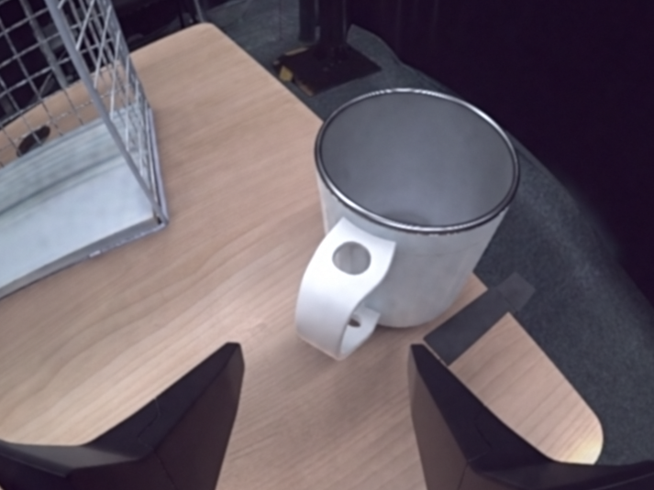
Question: Camera distance of the white mug located at <437, 194>? Roughly is fine.
Answer: 22 cm

Question: Camera distance of the spot at <652, 296>? Roughly is fine.
Answer: 73 cm

Question: Camera distance of the wire rack located at <61, 184>? Roughly is fine.
Answer: 28 cm

Question: Camera distance of the spot at <191, 103>? Roughly is fine.
Answer: 35 cm

Question: Camera distance of the spot at <494, 132>? Roughly is fine.
Answer: 16 cm

Question: Camera distance of the spot at <501, 292>? Roughly is fine.
Answer: 25 cm

Question: Give me the range from the camera to the spot at <515, 227>. Roughly is fine.
Answer: 105 cm

Question: Distance of the spot at <561, 197> from the lens? Roughly is fine.
Answer: 111 cm

